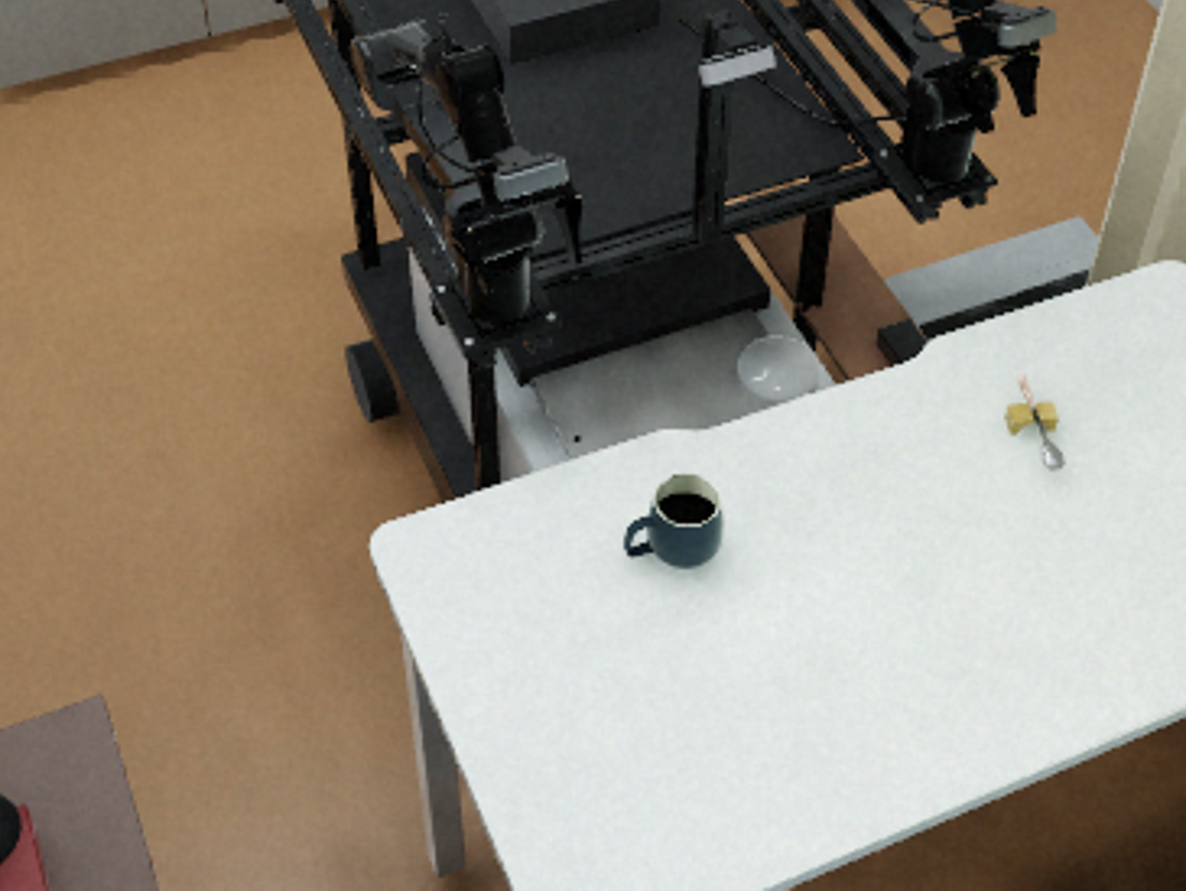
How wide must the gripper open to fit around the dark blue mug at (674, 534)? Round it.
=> about 0.1m
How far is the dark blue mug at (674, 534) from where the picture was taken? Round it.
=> about 2.2m
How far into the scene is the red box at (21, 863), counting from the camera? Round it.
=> about 2.1m
